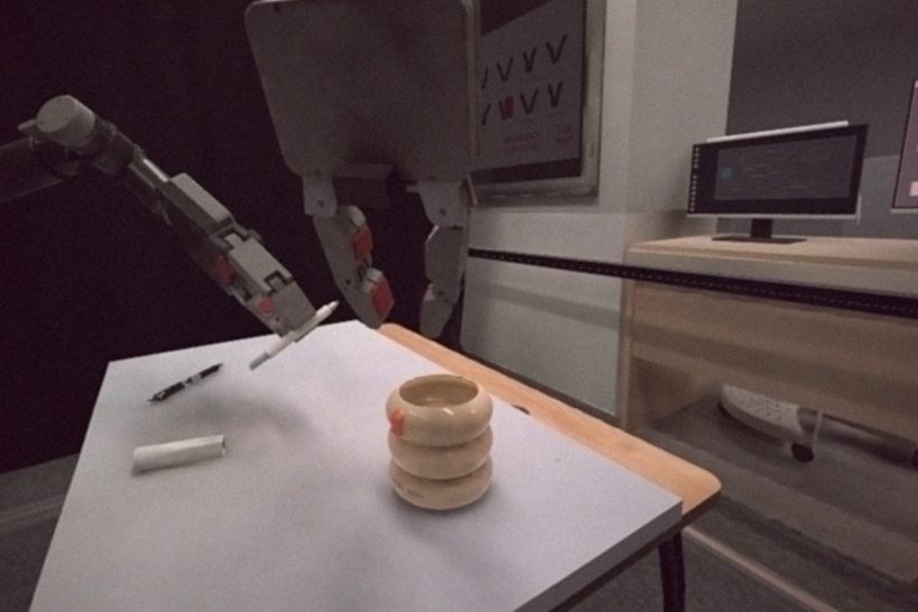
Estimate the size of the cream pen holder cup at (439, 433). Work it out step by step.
True span ≈ 13.1 cm
Edges: (439, 374), (439, 509)
Span in the image = 509 - 374 = 135 px
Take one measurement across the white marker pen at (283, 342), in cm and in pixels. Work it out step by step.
True span ≈ 13.2 cm
Edges: (249, 368), (338, 302)
Span in the image = √((338 - 249)² + (368 - 302)²) = 111 px
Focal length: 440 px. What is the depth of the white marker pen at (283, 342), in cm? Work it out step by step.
Distance = focal length · true span / span in the image = 440 · 13.2 / 111 = 52.3 cm
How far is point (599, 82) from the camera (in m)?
1.536
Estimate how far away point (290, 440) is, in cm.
53.5
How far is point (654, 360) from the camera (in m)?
1.553
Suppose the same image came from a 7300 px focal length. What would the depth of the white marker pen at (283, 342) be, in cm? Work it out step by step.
Distance = focal length · true span / span in the image = 7300 · 13.2 / 111 = 868.1 cm
